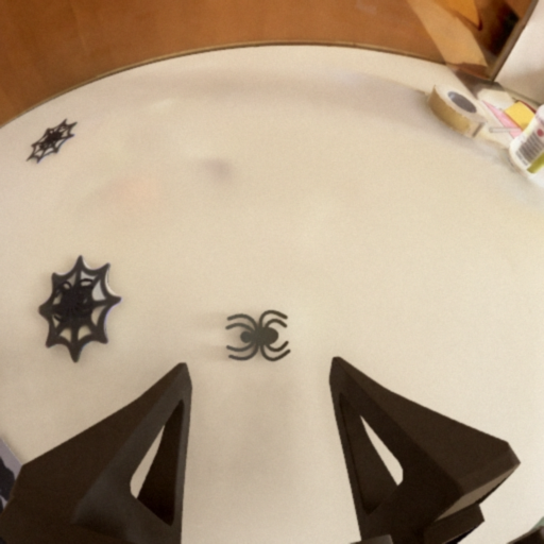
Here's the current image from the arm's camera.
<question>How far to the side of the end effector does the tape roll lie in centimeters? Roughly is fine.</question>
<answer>20 cm to the right</answer>
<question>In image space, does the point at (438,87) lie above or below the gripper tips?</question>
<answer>Above</answer>
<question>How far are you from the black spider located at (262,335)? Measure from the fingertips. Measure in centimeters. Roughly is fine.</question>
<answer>3 cm</answer>
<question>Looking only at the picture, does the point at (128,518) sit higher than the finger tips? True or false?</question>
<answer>False</answer>
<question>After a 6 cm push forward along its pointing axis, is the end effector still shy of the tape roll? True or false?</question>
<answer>True</answer>
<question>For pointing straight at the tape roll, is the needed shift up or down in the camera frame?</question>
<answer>Up</answer>
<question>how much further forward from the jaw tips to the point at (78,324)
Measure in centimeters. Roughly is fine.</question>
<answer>3 cm</answer>
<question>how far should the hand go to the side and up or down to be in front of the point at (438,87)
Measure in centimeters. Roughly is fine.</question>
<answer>20 cm to the right; 18 cm up</answer>
